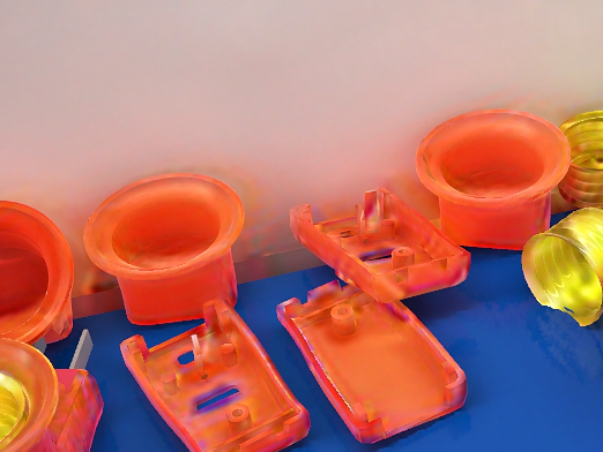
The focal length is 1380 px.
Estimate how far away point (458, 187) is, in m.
0.404
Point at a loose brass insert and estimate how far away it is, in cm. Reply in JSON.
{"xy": [578, 260], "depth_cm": 38.4}
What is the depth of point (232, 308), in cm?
36.9
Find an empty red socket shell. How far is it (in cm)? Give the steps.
Location: (497, 165)
Edge pixels: (417, 171), (557, 183)
Apparent size = √((557 - 417)² + (183 - 171)²) = 141 px
True size ≈ 3.9 cm
Distance from the camera = focal length × true size / apparent size = 1380 × 3.9 / 141 = 38.2 cm
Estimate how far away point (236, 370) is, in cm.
36.3
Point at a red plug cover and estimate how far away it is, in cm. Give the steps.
Location: (233, 354)
Edge pixels: (166, 421), (266, 353)
Apparent size = √((266 - 166)² + (421 - 353)²) = 121 px
True size ≈ 3.1 cm
Distance from the camera = focal length × true size / apparent size = 1380 × 3.1 / 121 = 35.4 cm
